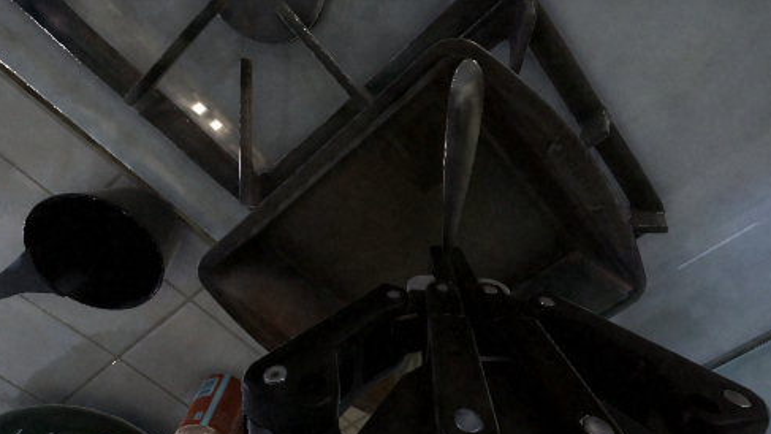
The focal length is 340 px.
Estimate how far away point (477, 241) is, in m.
0.26
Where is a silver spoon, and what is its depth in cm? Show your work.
Pixel: (464, 100)
Endpoints: (450, 251), (470, 58)
Size in pixels = √((470 - 450)² + (251 - 58)²) = 194 px
Actual size ≈ 8.7 cm
Distance = focal length × actual size / size in pixels = 340 × 8.7 / 194 = 15.2 cm
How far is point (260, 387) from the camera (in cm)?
7.7
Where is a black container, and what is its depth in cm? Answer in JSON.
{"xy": [78, 228], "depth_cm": 26.4}
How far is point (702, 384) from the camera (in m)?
0.09
